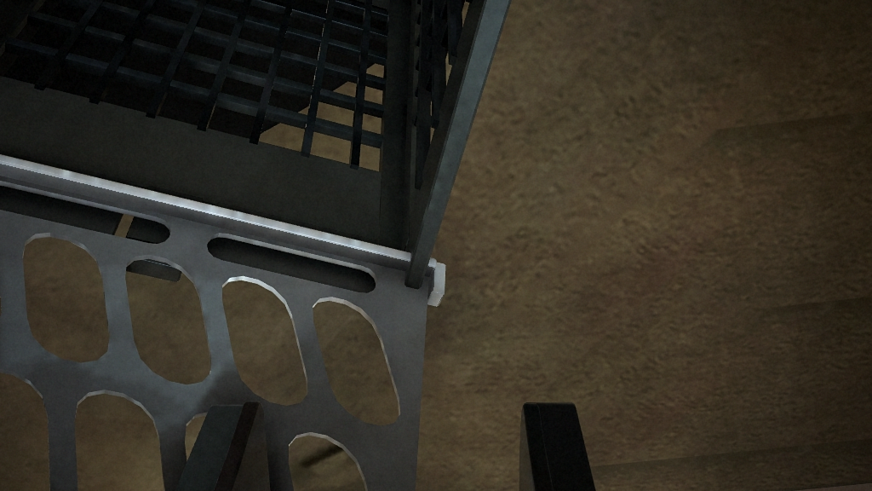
The forward distance from the fingertips along the gripper's axis to the grey dishwasher cutlery basket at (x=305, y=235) is two inches.
To aim directly at the grey dishwasher cutlery basket, the end effector must shift, in its own camera frame, up.
Centering the claw on the point at (x=88, y=43) means moving it four inches to the left and one inch up.
